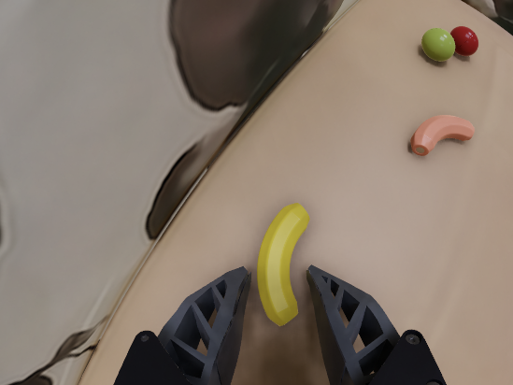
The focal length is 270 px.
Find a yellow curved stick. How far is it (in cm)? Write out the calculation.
Position in the image: (268, 273)
Edge pixels: (273, 321), (288, 205)
Apparent size = √((288 − 273)² + (321 − 205)²) = 117 px
Actual size ≈ 6.2 cm
Depth = focal length × actual size ÷ apparent size = 270 × 6.2 ÷ 117 = 14.3 cm
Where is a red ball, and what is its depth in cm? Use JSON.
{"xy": [463, 35], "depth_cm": 18.3}
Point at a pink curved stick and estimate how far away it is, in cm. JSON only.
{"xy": [448, 122], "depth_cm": 16.3}
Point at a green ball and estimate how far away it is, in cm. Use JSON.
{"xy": [443, 44], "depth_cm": 17.6}
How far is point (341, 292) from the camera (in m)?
0.106
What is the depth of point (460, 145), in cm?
17.8
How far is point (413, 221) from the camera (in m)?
0.160
